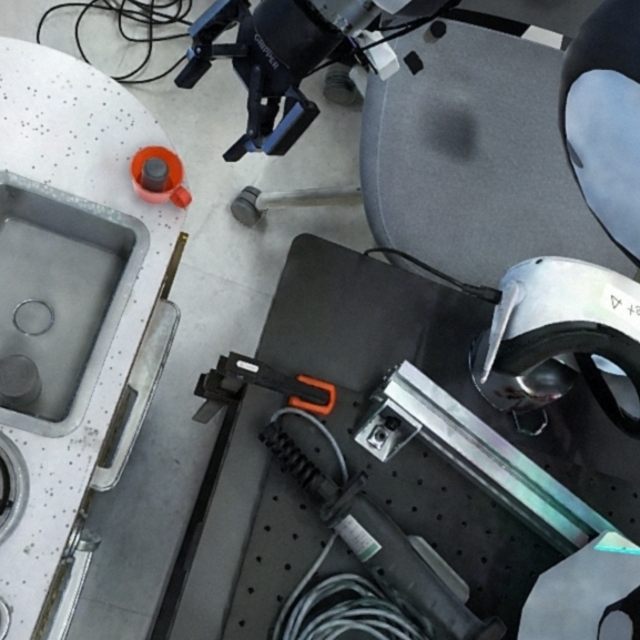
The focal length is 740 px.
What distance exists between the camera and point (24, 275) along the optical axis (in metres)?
0.840

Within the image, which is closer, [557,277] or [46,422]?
[557,277]

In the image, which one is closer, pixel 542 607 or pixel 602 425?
pixel 542 607

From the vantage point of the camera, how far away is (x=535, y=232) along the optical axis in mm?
1085

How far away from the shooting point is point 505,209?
1.078 meters

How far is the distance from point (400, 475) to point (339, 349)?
0.420 feet

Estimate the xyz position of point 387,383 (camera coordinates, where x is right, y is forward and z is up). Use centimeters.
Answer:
(6.0, 66.3, -5.6)

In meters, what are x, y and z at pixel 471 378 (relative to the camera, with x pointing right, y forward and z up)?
(0.150, 0.736, -0.058)

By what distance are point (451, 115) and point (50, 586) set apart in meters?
0.810

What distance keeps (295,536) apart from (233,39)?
4.043ft

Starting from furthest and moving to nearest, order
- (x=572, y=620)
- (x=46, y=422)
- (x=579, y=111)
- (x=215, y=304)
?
(x=215, y=304)
(x=46, y=422)
(x=572, y=620)
(x=579, y=111)

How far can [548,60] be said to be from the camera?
3.872ft

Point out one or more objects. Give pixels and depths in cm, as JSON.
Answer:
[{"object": "headset", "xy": [540, 321], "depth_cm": 60.2}, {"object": "grey cylinder", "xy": [20, 382], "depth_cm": 75.2}, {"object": "coiled grey cable", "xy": [316, 636], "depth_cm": 58.1}]

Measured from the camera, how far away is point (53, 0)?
148.5cm

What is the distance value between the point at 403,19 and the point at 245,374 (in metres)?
0.752

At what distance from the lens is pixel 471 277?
105.5 cm

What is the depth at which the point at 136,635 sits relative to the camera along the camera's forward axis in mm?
1223

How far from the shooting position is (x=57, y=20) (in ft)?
4.840
